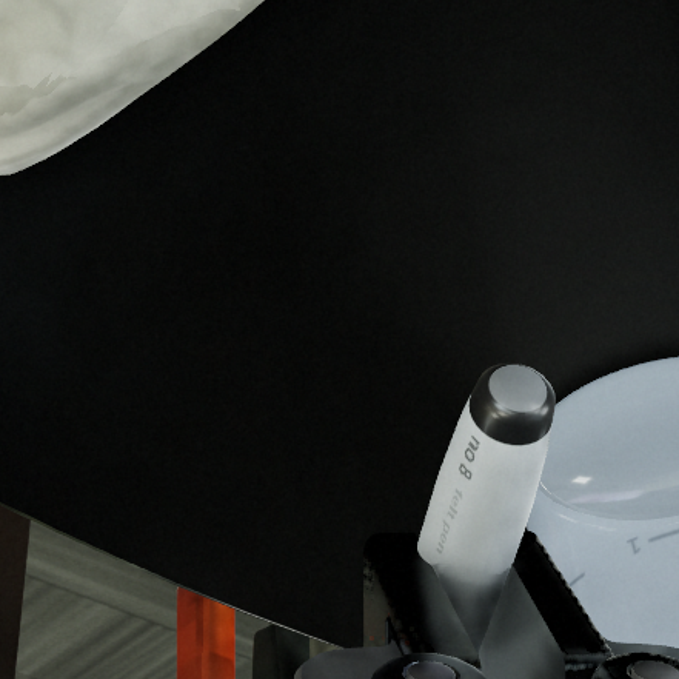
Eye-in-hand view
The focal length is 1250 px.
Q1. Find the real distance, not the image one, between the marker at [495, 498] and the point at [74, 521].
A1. 188 mm

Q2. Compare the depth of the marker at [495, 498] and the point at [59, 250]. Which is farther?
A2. the point at [59, 250]

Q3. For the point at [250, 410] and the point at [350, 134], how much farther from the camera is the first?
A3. 58 mm

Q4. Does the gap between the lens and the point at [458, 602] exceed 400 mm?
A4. no

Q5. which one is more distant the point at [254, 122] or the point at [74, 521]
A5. the point at [74, 521]

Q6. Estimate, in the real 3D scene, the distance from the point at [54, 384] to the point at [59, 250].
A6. 41 mm

